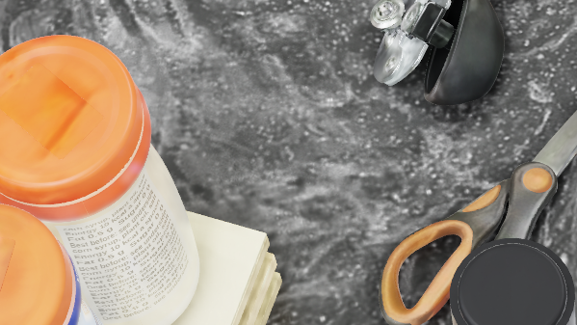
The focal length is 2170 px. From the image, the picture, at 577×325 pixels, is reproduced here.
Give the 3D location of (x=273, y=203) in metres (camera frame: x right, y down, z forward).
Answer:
(-0.008, 0.021, 1.118)

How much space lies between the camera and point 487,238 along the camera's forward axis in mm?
1094

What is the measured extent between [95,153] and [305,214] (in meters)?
0.249

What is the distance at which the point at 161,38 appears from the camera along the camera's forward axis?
117.2cm

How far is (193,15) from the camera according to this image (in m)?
1.176

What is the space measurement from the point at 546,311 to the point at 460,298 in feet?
0.088

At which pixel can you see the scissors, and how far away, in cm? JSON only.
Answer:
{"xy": [524, 192], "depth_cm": 109.1}

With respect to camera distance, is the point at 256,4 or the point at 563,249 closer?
the point at 563,249

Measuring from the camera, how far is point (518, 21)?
3.768 ft

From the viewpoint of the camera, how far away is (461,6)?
1141mm

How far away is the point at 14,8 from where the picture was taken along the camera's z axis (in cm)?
119.3

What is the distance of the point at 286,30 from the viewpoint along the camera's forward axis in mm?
1164

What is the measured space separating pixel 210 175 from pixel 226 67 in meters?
0.065

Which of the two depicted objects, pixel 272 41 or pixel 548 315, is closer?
pixel 548 315

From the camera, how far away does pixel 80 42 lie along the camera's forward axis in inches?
35.70

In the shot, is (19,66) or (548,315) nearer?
(548,315)

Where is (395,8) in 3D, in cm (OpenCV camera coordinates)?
(5.6, -8.0, 112.7)

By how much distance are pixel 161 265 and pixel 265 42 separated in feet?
0.727
